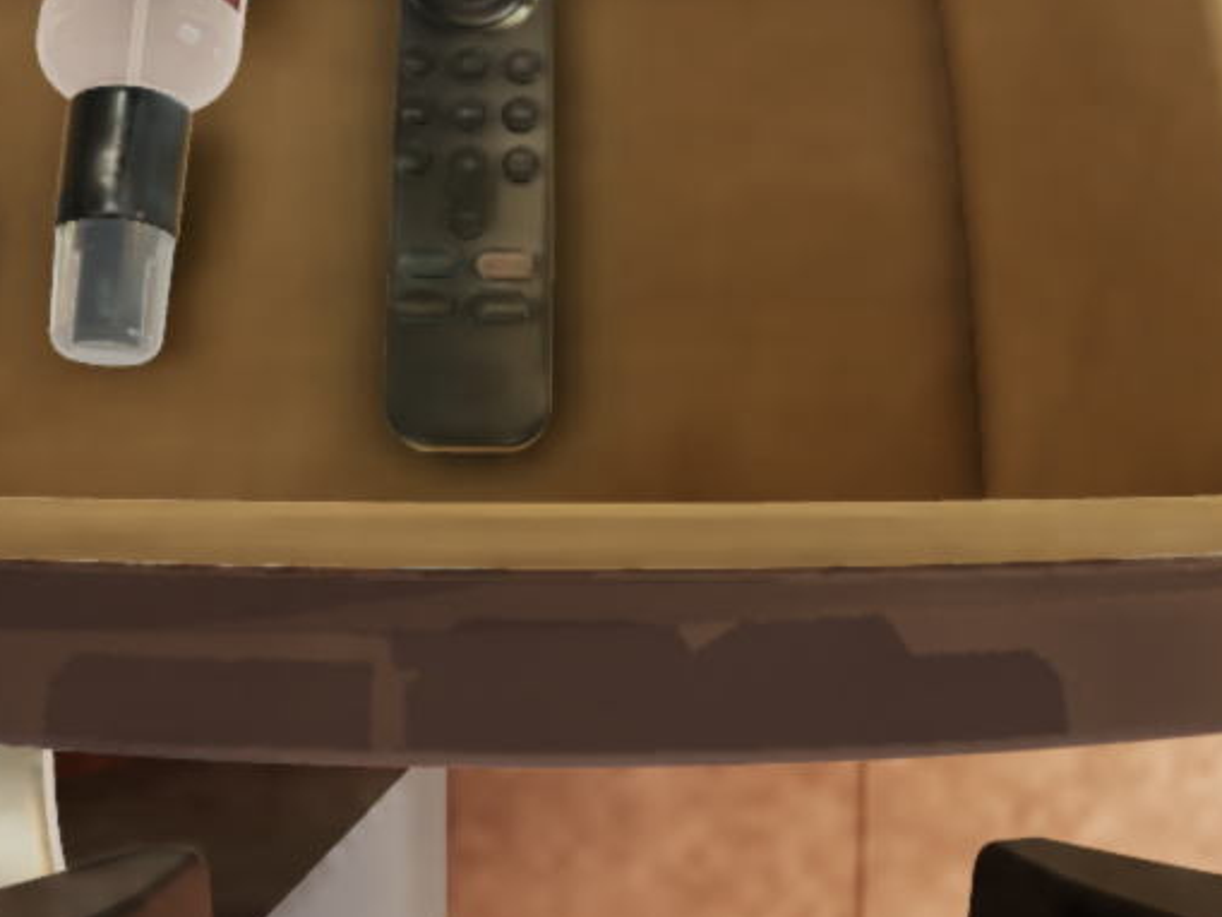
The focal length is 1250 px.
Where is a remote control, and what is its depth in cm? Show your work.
Pixel: (445, 118)
Endpoints: (394, 151), (552, 151)
Span in the image = 552 − 394 = 158 px
Real span ≈ 3.4 cm
Distance = focal length × real span / span in the image = 1250 × 3.4 / 158 = 26.9 cm
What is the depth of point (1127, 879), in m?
0.06
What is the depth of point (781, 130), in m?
0.28
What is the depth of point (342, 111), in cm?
28.5
